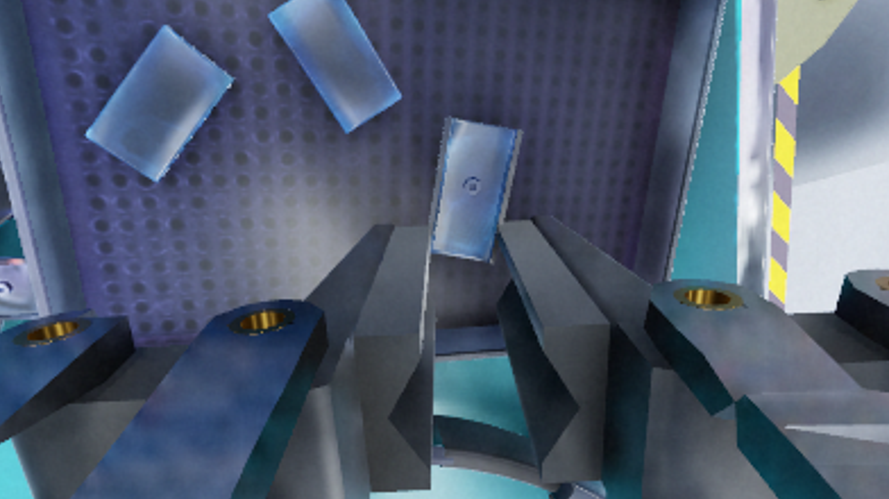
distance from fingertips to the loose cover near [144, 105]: 74 mm
